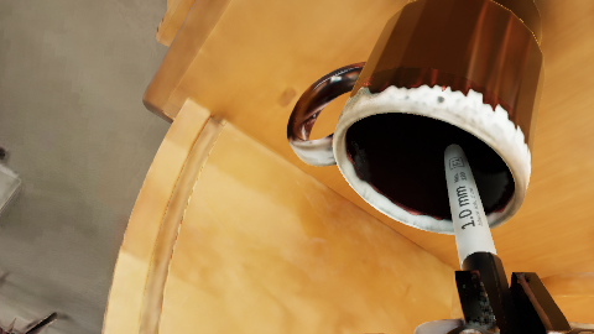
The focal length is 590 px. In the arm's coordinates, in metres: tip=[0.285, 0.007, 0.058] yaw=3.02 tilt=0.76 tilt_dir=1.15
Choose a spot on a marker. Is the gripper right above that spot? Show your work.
Marker: pixel (454, 161)
Spot straight below the gripper: (495, 285)
Gap right in the image ≈ -0.023 m
Gap up in the image ≈ -0.036 m (measured in the arm's xy plane; from this camera angle, the point appears above the landing spot)
Image right, in the arm's axes = (cos(yaw), sin(yaw)) = (cos(3.02), sin(3.02)) = (-0.993, 0.121)
Image up, in the arm's axes = (-sin(yaw), cos(yaw)) = (-0.121, -0.993)
Move = gap right × image right + gap up × image up = -0.023 × (-0.993, 0.121) + (-0.036) × (-0.121, -0.993) = (0.027, 0.033) m
Goal = tip + move = (0.285, 0.007) + (0.027, 0.033) = (0.312, 0.040) m
Length of the move = √(0.027² + 0.033²) = 0.043 m
Lined up (within 0.02 m)? 0.043 ≥ 0.02, so no
